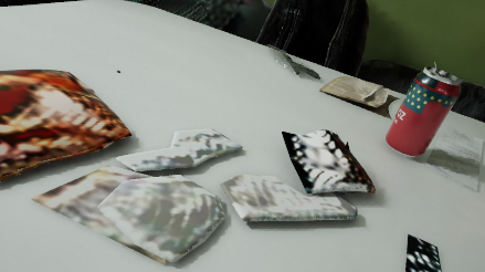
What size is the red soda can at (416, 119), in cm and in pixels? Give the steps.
Actual size ≈ 13.3 cm
Endpoints: (397, 152), (445, 72)
Size in the image = sqrt((445 - 397)^2 + (152 - 72)^2) = 93 px
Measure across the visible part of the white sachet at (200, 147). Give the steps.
Actual size ≈ 11.1 cm
Endpoints: (137, 153), (238, 144)
Size in the image = sqrt((238 - 137)^2 + (153 - 144)^2) = 101 px
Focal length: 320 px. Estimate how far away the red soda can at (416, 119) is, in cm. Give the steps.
Depth = focal length * actual size / size in the image = 320 * 13.3 / 93 = 45.8 cm
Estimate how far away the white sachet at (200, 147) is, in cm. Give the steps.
Depth = focal length * actual size / size in the image = 320 * 11.1 / 101 = 35.2 cm
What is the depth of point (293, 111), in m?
0.523
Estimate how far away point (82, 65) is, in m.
0.456
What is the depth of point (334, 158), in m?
0.373
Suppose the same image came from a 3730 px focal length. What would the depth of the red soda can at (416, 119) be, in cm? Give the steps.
Depth = focal length * actual size / size in the image = 3730 * 13.3 / 93 = 533.4 cm
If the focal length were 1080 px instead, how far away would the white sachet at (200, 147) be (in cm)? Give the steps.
Depth = focal length * actual size / size in the image = 1080 * 11.1 / 101 = 118.7 cm
